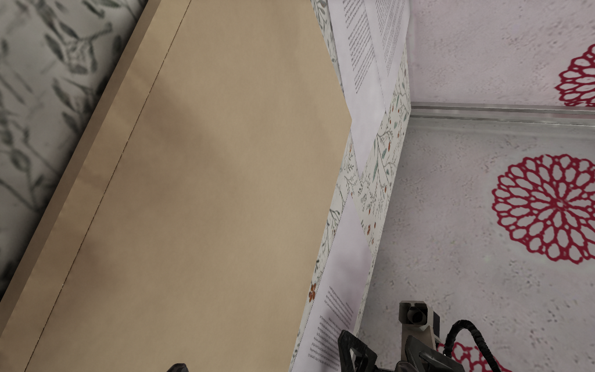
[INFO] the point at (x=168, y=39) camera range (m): 0.120
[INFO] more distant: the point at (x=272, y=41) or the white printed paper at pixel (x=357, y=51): white printed paper at pixel (x=357, y=51)
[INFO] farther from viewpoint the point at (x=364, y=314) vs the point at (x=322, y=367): point at (x=364, y=314)
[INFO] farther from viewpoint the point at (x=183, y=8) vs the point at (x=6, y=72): point at (x=183, y=8)
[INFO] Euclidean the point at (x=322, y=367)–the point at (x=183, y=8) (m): 0.385
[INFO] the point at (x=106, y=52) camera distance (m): 0.117
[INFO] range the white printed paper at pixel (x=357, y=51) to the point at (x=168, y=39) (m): 0.264
